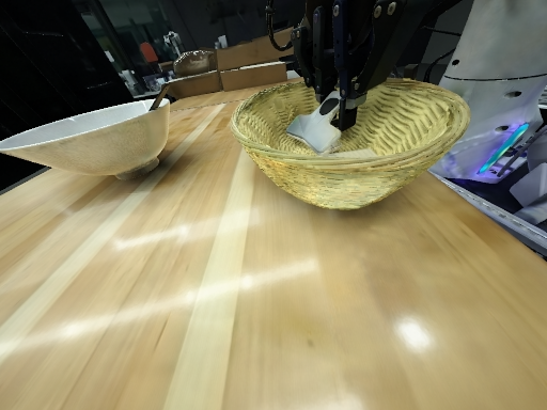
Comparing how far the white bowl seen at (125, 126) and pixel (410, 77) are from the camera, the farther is pixel (410, 77).
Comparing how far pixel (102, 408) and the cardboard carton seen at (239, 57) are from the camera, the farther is the cardboard carton seen at (239, 57).
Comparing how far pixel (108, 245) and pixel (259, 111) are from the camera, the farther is pixel (259, 111).
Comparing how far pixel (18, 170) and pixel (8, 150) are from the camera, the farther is pixel (18, 170).
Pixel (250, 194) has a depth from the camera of 16.7cm.
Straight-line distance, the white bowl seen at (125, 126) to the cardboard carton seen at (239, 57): 69.3cm.
